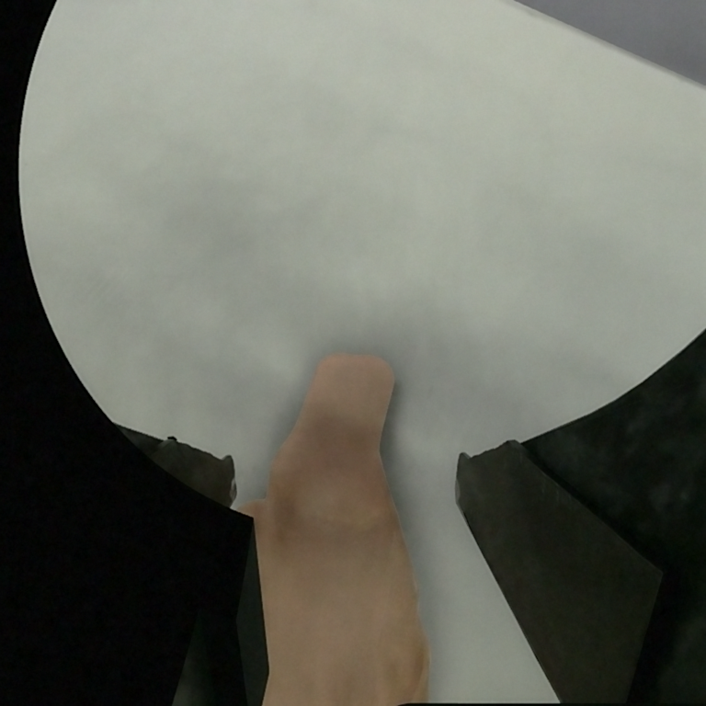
Query: Distance, point <704, 73> to point <533, 536>? I need it in cm.
Result: Roughly 32.7 cm
Query: Looking at this photo, is point <533, 536> or point <704, 73> farther from where the picture was taken?
Result: Point <704, 73>
Query: What distance is point <131, 536> from the camera at? I need it in cm.
Result: Roughly 1.6 cm
